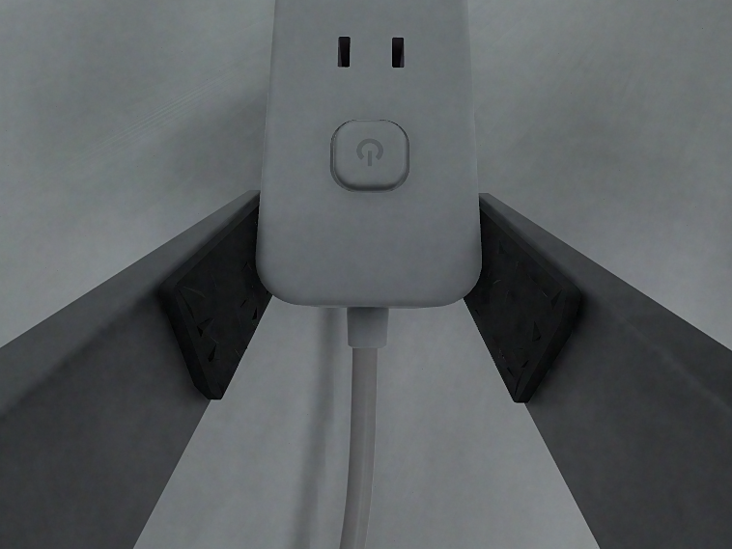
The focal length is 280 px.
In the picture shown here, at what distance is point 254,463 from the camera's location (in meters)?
0.108

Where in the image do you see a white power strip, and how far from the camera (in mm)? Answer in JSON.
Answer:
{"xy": [338, 160], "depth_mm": 60}

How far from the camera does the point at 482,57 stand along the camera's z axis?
0.450ft

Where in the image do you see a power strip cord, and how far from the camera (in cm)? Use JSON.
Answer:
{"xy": [364, 378], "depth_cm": 7.1}

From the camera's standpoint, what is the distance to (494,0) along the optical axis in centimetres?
14.3

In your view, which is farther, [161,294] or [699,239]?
[699,239]

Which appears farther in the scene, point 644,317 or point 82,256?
point 82,256

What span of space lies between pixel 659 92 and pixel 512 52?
7.2 cm

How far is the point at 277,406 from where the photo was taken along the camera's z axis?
11.1 centimetres

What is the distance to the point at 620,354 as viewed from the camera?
3.1 cm

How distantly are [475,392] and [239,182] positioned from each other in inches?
5.28

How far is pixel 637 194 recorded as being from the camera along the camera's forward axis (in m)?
0.126

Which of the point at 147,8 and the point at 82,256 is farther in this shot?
the point at 147,8

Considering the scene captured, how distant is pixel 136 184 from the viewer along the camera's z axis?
4.96 inches

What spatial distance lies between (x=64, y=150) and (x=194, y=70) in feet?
0.227

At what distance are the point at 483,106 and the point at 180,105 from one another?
143 mm

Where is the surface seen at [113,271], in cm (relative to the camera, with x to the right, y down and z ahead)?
(-10.7, -0.1, 12.0)

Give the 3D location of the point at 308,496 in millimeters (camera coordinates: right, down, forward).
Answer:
(-22, 83, 106)

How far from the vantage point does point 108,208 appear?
0.407 ft
